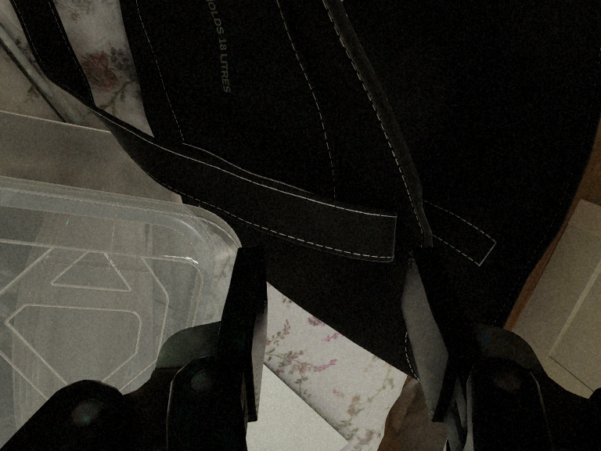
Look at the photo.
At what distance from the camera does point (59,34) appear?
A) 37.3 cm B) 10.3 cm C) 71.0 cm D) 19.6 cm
A) 37.3 cm
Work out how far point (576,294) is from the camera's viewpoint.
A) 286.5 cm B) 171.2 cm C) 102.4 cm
B) 171.2 cm
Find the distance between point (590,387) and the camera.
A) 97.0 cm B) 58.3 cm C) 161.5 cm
C) 161.5 cm
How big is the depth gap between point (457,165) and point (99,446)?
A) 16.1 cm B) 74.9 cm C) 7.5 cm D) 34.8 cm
D) 34.8 cm
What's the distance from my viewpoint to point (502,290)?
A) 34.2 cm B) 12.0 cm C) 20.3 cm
A) 34.2 cm
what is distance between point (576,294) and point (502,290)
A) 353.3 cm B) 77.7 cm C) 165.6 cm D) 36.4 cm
C) 165.6 cm
